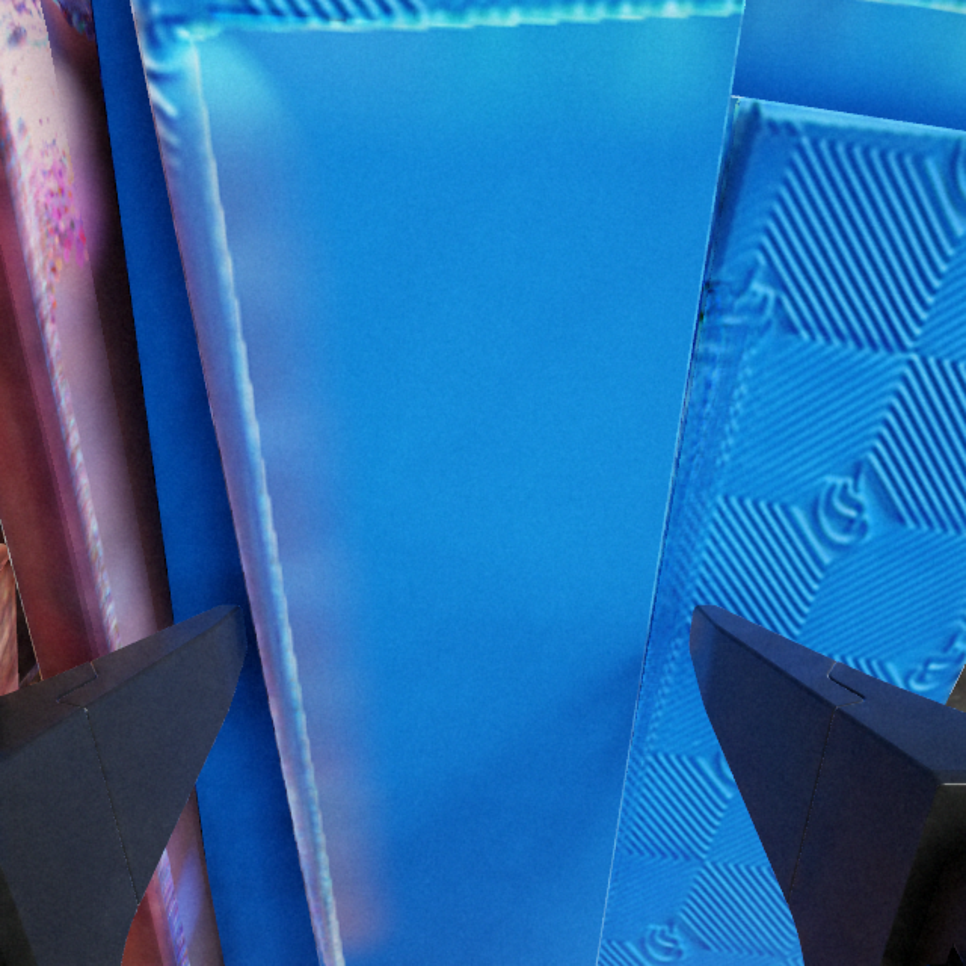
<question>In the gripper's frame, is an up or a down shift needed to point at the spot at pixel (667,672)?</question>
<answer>down</answer>
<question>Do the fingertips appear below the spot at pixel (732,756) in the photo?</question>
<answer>no</answer>
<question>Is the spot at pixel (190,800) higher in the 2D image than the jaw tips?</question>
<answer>no</answer>
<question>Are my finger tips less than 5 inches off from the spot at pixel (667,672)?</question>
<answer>yes</answer>
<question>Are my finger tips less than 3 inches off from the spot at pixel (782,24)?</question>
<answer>no</answer>
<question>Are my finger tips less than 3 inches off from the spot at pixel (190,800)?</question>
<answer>no</answer>
